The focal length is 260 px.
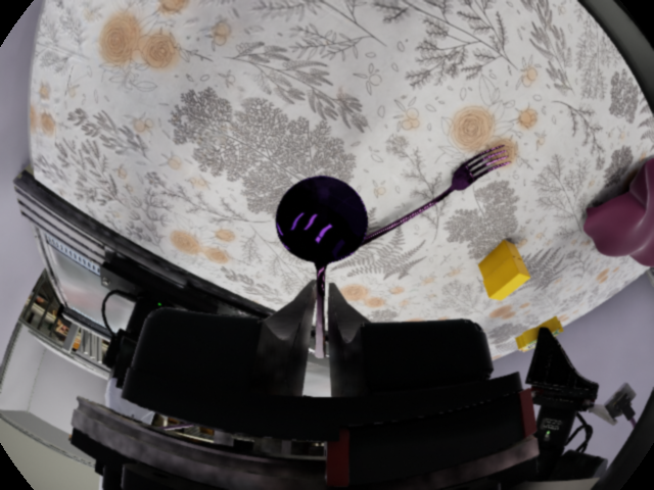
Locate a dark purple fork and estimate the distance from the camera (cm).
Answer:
(463, 178), 20.0 cm

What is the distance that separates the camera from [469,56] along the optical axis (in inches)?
5.06

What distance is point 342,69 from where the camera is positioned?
14.6 cm

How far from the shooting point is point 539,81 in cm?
12.8

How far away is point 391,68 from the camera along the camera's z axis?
0.469 feet

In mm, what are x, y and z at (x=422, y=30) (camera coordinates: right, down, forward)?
(61, -137, 120)

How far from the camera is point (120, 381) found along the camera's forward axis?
201mm

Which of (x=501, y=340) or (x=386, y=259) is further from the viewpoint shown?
(x=501, y=340)

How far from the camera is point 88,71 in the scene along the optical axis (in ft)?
0.388

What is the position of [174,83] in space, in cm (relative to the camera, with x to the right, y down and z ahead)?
(-11.1, -11.8, 14.4)

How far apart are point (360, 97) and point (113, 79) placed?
0.645 feet

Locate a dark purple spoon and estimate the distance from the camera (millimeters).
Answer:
(322, 209), 111 millimeters

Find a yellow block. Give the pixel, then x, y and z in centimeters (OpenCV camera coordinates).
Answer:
(500, 284), at (19.3, 4.4, 24.8)

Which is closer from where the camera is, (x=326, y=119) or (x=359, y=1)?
(x=359, y=1)

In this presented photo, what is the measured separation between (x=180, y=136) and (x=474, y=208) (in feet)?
0.895

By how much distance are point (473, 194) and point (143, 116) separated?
0.297m

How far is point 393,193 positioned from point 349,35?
0.440 ft

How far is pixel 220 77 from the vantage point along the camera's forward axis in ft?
0.478

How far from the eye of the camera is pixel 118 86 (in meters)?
0.136

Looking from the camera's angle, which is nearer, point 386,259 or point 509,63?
point 509,63
